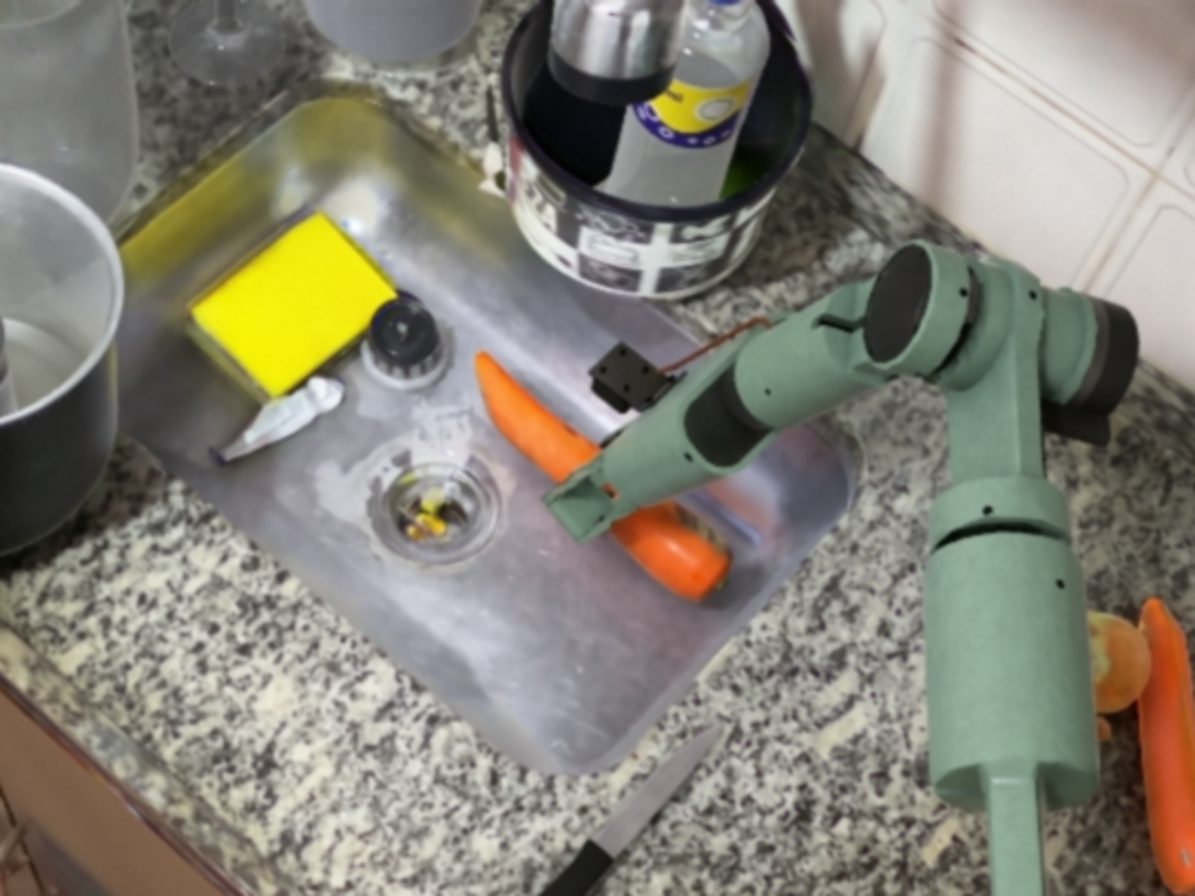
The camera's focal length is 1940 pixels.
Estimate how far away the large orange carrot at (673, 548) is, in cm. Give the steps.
Actual span ≈ 4.3 cm
Endpoints: (651, 574), (702, 517)
Span in the image = √((702 − 651)² + (574 − 517)²) = 76 px
Distance from the camera = focal length × actual span ÷ span in the image = 1940 × 4.3 ÷ 76 = 109.8 cm
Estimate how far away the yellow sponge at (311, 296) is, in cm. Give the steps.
Actual span ≈ 11.0 cm
Endpoints: (225, 370), (360, 256)
Span in the image = √((360 − 225)² + (370 − 256)²) = 177 px
Distance from the camera = focal length × actual span ÷ span in the image = 1940 × 11.0 ÷ 177 = 120.6 cm
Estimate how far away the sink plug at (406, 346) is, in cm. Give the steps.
Actual span ≈ 5.1 cm
Endpoints: (386, 384), (426, 310)
Span in the image = √((426 − 386)² + (384 − 310)²) = 84 px
Distance from the camera = focal length × actual span ÷ span in the image = 1940 × 5.1 ÷ 84 = 117.8 cm
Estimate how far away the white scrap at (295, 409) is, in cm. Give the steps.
Actual span ≈ 9.0 cm
Endpoints: (215, 456), (340, 384)
Span in the image = √((340 − 215)² + (456 − 384)²) = 144 px
Distance from the camera = focal length × actual span ÷ span in the image = 1940 × 9.0 ÷ 144 = 121.2 cm
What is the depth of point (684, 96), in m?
0.94
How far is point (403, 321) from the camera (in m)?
1.17
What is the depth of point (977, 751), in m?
0.71
